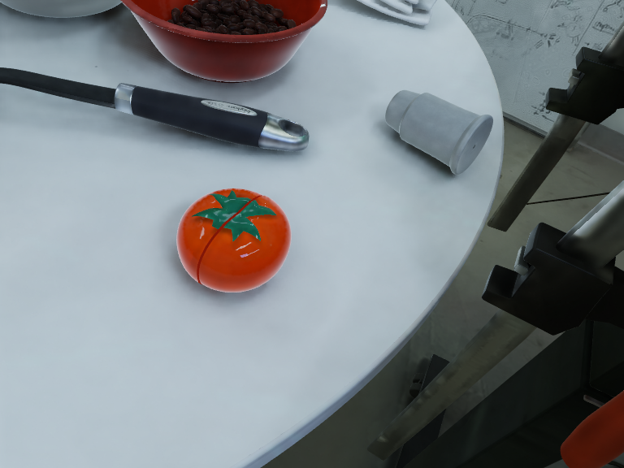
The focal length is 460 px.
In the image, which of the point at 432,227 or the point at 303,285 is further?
the point at 432,227

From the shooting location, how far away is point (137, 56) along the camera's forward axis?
1.256 ft

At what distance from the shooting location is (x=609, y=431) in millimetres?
243

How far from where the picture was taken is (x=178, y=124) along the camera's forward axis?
1.007ft

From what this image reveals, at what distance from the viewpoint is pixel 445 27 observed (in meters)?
0.498

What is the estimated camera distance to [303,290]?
25.8cm

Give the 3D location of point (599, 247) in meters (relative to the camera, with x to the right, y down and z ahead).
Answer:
(0.117, 0.005, 0.189)

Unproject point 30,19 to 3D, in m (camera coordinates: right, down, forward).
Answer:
(-0.242, -0.185, 0.397)

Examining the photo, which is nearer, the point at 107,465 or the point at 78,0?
the point at 107,465

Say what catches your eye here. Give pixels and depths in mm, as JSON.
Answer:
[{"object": "grey container", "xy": [459, 138], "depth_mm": 311}, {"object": "black spoon", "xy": [204, 111], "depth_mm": 305}, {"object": "red tomato", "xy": [225, 258], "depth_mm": 215}]

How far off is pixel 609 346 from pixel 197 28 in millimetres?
413

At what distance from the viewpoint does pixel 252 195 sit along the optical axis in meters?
0.244

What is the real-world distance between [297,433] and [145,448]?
67mm

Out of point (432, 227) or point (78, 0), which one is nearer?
point (432, 227)

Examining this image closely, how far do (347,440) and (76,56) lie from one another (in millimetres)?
814

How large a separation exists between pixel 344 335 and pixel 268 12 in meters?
0.315

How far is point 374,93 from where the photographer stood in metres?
0.396

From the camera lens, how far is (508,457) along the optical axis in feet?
1.476
